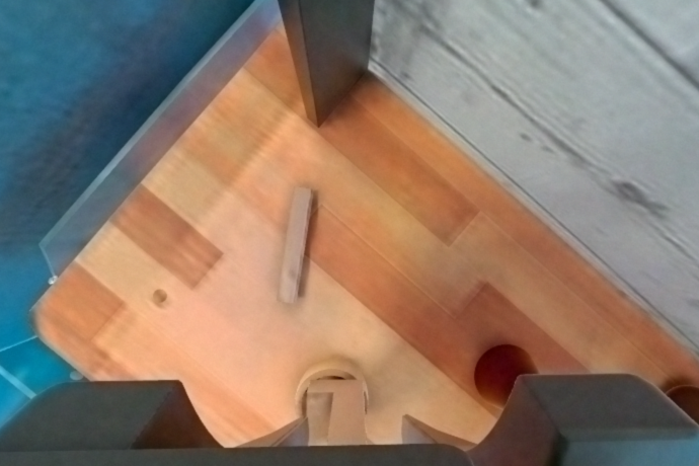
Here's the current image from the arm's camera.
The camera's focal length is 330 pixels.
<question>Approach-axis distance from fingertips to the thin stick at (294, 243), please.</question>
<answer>Around 67 mm</answer>
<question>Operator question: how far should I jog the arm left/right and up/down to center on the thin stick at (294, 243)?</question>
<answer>Left by 34 mm, up by 60 mm</answer>
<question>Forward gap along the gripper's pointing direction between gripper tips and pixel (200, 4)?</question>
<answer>Around 166 mm</answer>
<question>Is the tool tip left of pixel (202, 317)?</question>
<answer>Nope</answer>
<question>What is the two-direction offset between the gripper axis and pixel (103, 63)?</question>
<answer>Left by 151 mm, up by 156 mm</answer>
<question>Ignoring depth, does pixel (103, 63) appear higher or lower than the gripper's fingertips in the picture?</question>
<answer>Higher</answer>
